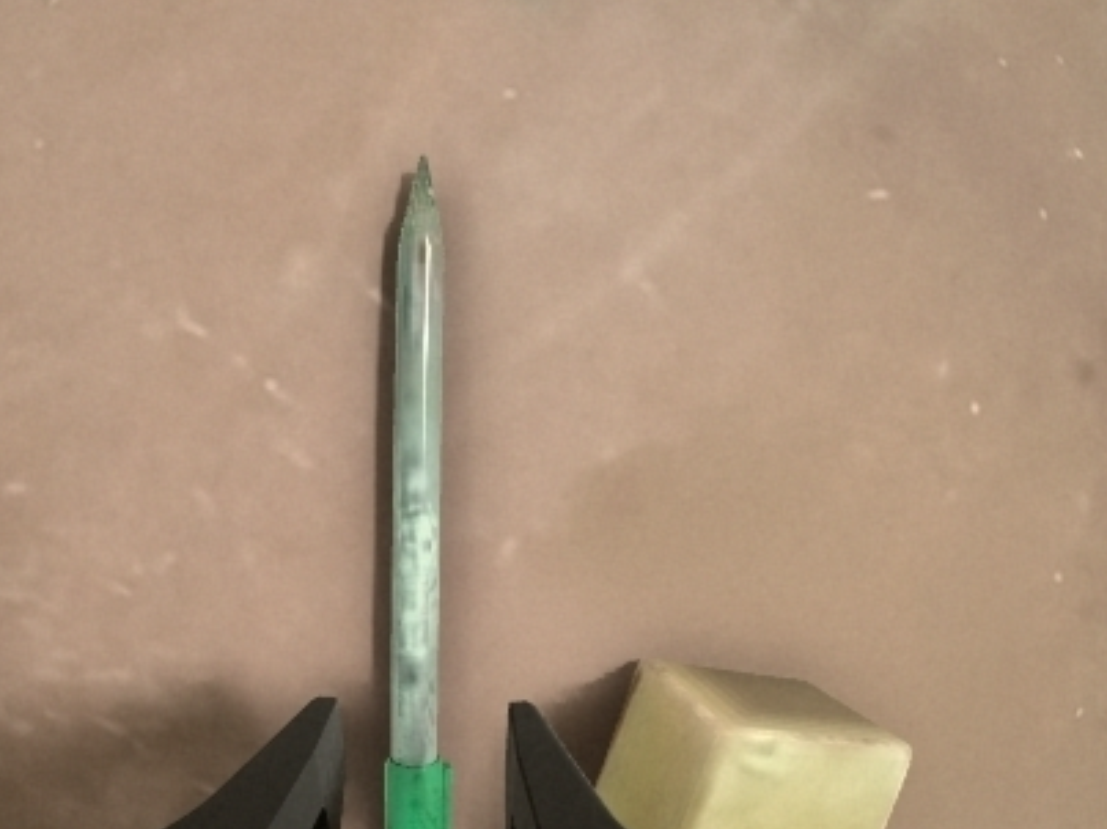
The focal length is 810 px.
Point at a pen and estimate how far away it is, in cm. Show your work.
Pixel: (418, 248)
Opposite edges: (412, 765), (421, 156)
Size in the image = sqrt((421 - 412)^2 + (765 - 156)^2) = 609 px
Real size ≈ 10.1 cm
Depth = focal length * real size / size in the image = 810 * 10.1 / 609 = 13.4 cm
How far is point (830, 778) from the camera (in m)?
0.098
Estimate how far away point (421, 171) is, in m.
0.131
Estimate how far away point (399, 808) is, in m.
0.123
